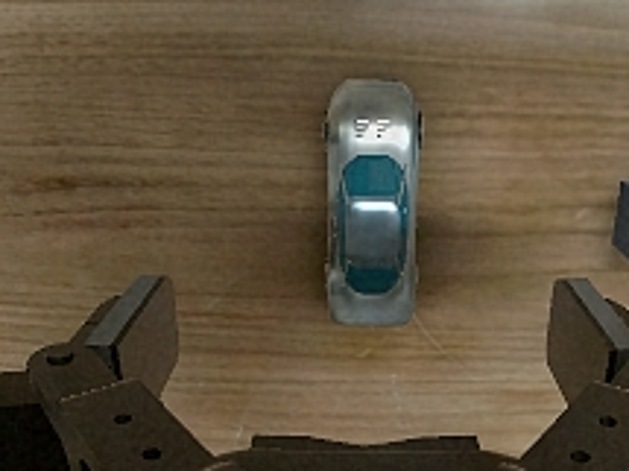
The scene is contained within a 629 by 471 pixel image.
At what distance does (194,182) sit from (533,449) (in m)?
0.190

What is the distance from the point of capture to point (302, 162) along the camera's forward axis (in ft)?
0.787

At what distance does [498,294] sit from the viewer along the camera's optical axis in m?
0.251

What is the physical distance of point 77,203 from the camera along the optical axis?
251 mm

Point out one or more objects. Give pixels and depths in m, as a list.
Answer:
- grey toy car [373, 127]: 0.221 m

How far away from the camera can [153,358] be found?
0.440 ft

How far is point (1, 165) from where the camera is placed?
9.80 inches

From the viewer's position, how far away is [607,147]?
0.229 metres

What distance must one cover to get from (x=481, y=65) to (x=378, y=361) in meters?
0.121

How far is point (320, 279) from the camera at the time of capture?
0.254 m

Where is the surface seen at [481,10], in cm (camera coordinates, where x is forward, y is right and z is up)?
(21.7, 5.7, 7.7)

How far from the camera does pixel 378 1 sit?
21.9cm

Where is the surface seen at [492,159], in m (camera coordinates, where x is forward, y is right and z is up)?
(0.234, 0.064, 0.027)

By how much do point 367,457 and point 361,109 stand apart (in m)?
0.154
